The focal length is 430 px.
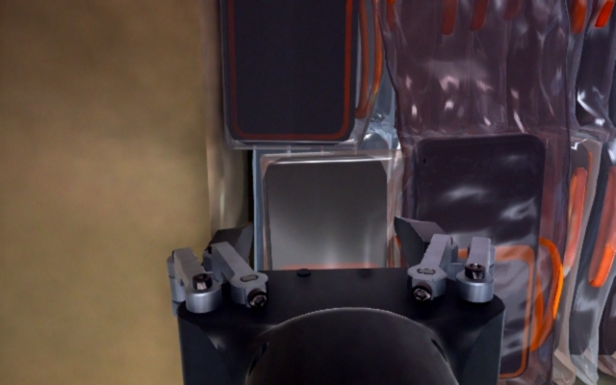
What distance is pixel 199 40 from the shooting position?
6.91 inches

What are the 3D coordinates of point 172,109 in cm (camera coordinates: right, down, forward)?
(-5.6, -3.5, 18.0)

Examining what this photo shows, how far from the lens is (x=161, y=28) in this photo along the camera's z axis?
17.1cm

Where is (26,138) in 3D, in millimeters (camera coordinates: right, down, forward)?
(-110, -21, 168)

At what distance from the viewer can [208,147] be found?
0.19m

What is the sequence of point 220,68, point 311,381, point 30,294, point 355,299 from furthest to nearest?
point 220,68 > point 30,294 > point 355,299 > point 311,381

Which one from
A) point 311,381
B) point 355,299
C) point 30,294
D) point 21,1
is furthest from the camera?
point 30,294

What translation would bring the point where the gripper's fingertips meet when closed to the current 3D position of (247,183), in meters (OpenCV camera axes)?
(-0.054, -0.023, 0.085)

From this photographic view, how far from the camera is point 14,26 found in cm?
15.8

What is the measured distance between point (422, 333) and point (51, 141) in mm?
157

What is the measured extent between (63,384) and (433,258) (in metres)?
0.17

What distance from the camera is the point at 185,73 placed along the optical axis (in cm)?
17.7

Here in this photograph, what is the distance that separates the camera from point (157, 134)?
181mm

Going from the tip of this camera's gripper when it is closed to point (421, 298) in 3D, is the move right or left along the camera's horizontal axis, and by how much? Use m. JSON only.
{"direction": "right", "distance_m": 0.023}

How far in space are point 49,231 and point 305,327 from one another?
0.455ft

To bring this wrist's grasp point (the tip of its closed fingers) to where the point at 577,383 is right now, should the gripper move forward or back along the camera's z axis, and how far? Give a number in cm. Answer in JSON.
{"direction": "forward", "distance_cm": 3.8}

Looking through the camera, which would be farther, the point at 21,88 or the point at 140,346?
the point at 140,346

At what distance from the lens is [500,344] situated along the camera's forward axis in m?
0.12

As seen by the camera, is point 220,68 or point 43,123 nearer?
point 43,123

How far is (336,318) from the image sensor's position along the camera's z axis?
9.1cm

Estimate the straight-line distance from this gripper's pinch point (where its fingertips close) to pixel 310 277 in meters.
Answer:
0.10

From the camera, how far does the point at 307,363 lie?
79mm

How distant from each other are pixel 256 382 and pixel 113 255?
12.7 cm

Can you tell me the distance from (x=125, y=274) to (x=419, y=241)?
0.13 metres

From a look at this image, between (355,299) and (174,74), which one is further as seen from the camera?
(174,74)

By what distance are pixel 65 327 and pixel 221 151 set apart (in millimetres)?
107

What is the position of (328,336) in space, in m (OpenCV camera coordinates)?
(0.004, 0.028, 0.085)
